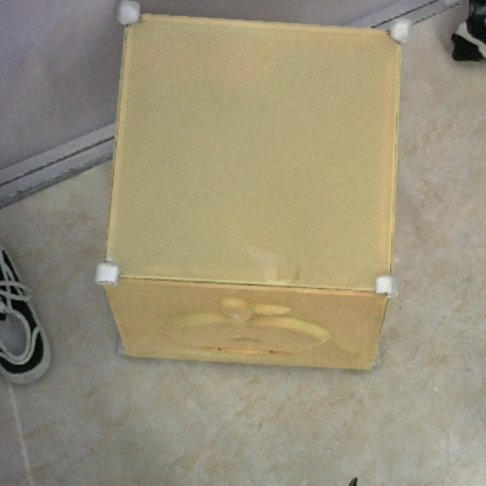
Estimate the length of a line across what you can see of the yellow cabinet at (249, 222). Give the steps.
Actual size ≈ 48.2 cm
Endpoints: (240, 363), (263, 22)
Apparent size = sqrt((263 - 240)^2 + (363 - 22)^2) = 342 px
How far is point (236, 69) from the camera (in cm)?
198.3
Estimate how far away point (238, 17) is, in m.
2.21
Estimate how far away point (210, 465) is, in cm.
217.5
